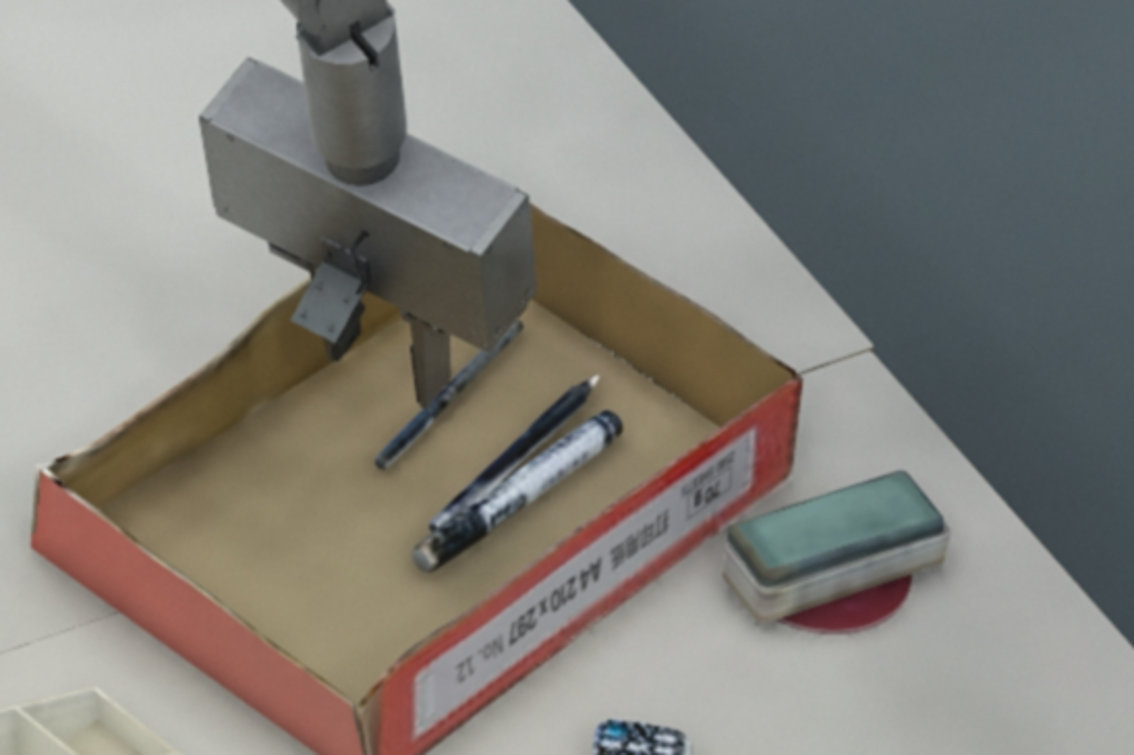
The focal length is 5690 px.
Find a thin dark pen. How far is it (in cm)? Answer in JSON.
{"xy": [471, 374], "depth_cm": 300.2}
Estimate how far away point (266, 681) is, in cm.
280.5
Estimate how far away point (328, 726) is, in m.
2.785
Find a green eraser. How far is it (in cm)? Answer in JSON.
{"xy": [799, 540], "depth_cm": 288.8}
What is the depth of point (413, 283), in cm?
278.0
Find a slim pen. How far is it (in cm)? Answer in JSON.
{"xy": [496, 476], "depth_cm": 294.6}
